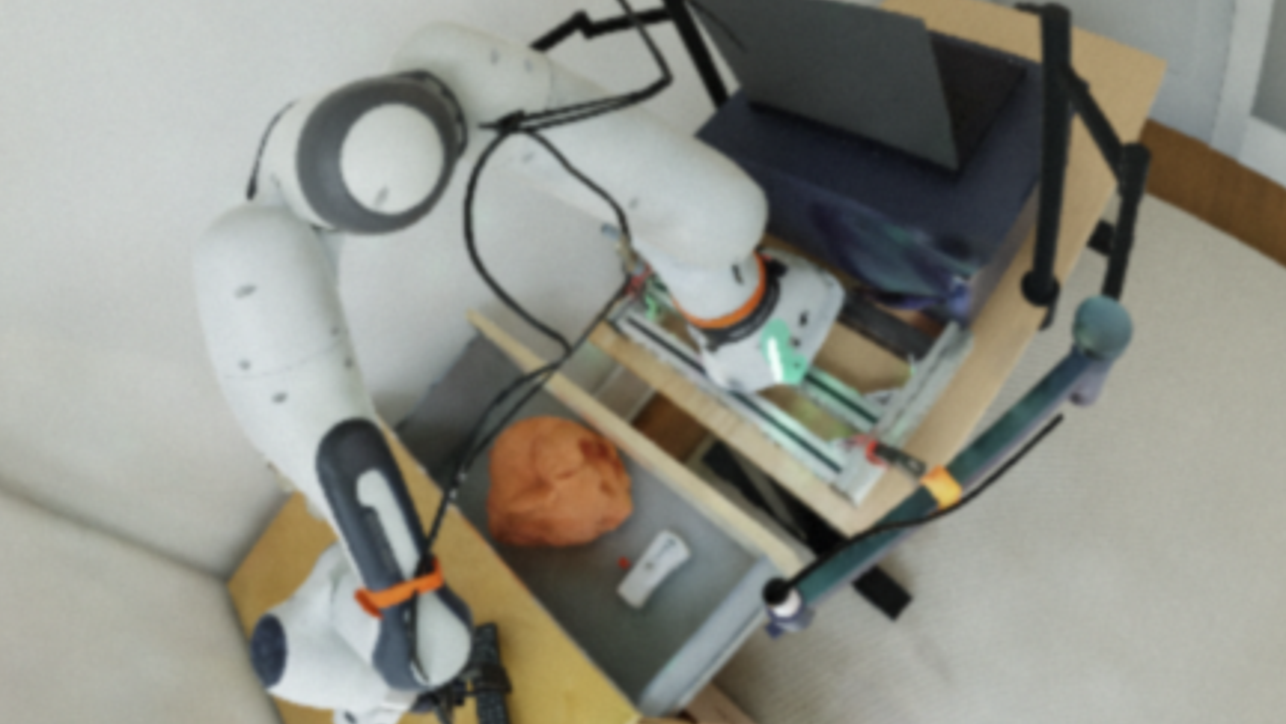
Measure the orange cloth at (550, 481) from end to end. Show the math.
True size ≈ 24.0 cm
Edges: (491, 481), (631, 481)
Size in pixels = 631 − 491 = 140 px
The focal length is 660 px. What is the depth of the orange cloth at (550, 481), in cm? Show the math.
Depth = focal length × true size ÷ size in pixels = 660 × 24.0 ÷ 140 = 113.1 cm
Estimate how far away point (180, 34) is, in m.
0.772
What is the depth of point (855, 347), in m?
0.855
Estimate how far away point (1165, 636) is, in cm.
91.3
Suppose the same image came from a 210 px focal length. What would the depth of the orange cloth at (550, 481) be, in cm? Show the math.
Depth = focal length × true size ÷ size in pixels = 210 × 24.0 ÷ 140 = 36.0 cm
